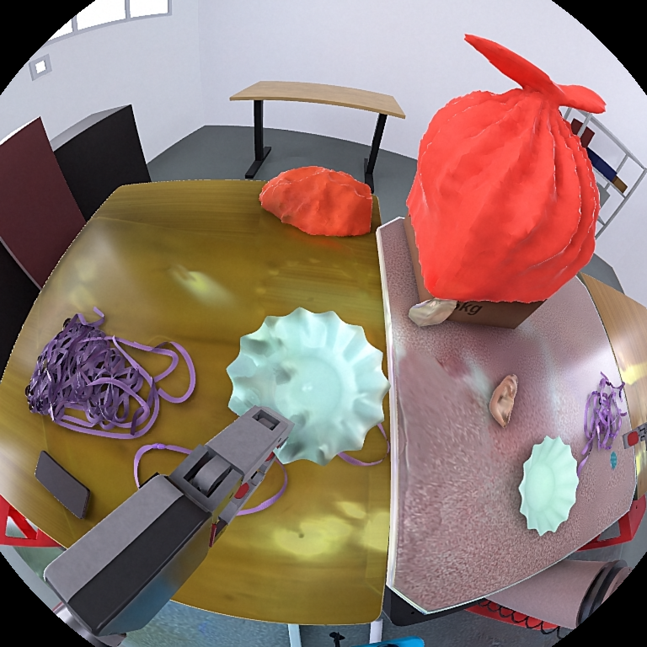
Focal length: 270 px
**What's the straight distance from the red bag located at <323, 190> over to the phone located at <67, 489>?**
Roughly 814 mm

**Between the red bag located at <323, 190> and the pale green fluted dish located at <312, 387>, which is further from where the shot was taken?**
The red bag

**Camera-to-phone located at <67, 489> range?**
Roughly 255 mm

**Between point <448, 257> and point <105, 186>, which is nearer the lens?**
Point <448, 257>

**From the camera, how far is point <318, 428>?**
Roughly 307 mm

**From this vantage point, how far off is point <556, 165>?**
Roughly 218 mm

